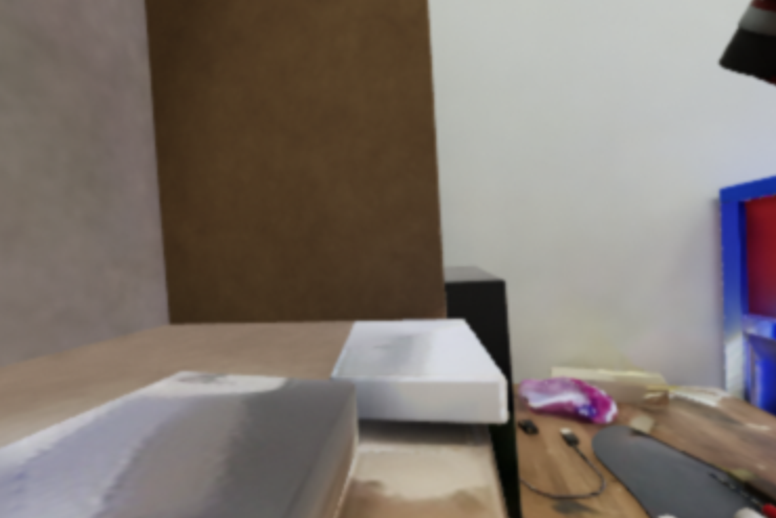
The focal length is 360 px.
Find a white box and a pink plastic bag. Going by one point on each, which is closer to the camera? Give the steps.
White box: at (401, 365), depth ≈ 6.5 cm
Pink plastic bag: at (575, 399), depth ≈ 53.9 cm
Depths: 6.5 < 53.9
Answer: white box
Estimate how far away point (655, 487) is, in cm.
37.7
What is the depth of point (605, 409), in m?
0.532
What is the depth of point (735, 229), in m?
0.611
